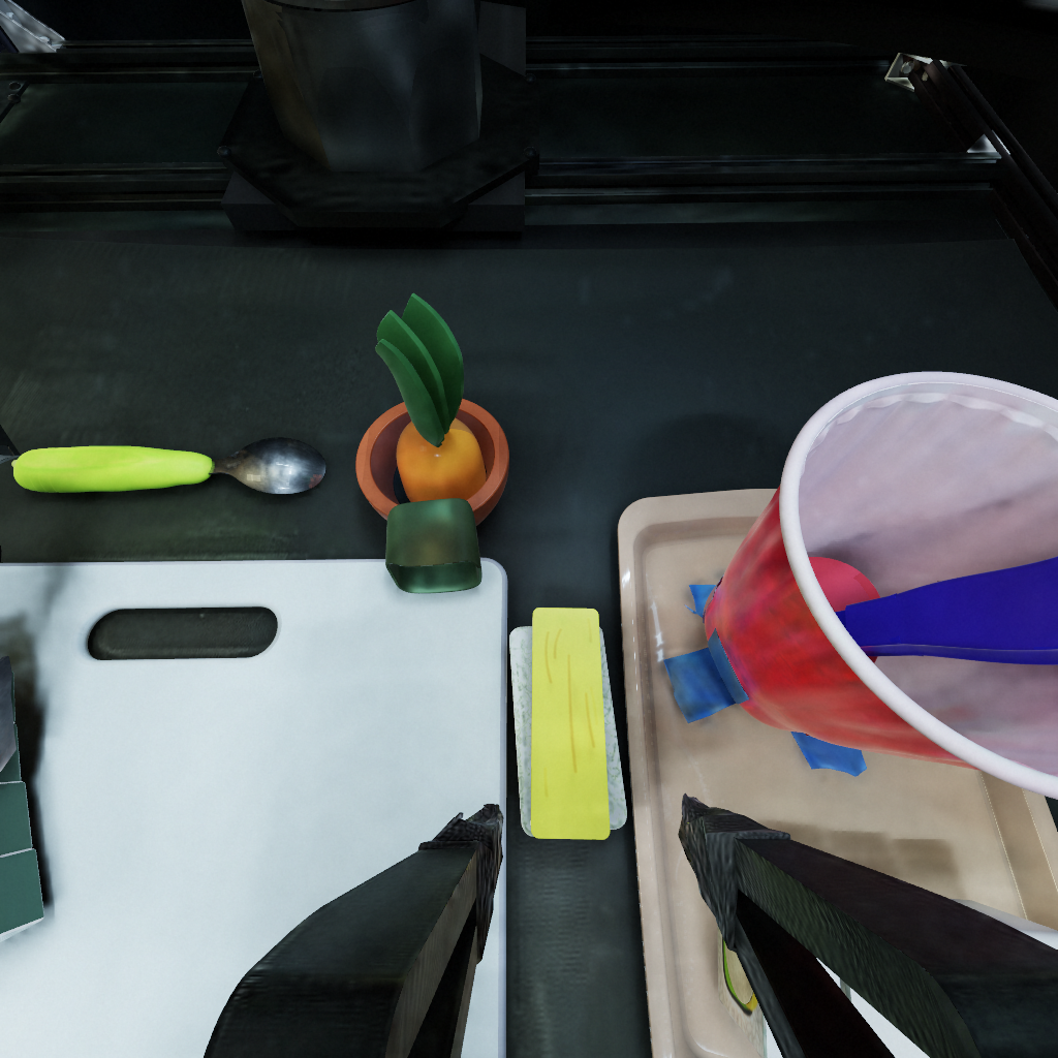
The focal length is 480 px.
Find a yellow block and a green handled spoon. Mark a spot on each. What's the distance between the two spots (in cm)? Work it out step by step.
Yellow block: pixel (558, 636), depth ≈ 17.7 cm
Green handled spoon: pixel (163, 466), depth ≈ 22.7 cm
Difference across the image ≈ 19.6 cm
Depth difference = 22.7 − 17.7 = 5.0 cm
Total distance = √(difference across the image² + depth difference²) = √(19.6² + 5.0²) = 20.2 cm
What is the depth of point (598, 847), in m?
0.179
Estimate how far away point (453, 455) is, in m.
0.196
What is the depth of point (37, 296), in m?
0.295
